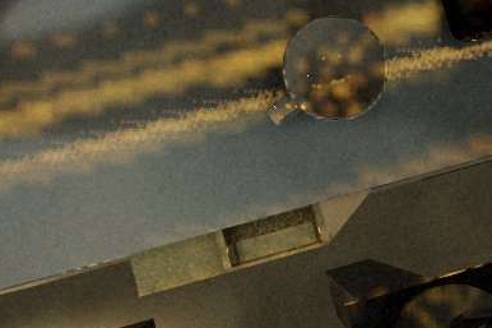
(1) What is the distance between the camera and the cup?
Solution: Somewhere near 582 mm.
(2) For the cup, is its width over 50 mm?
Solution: yep
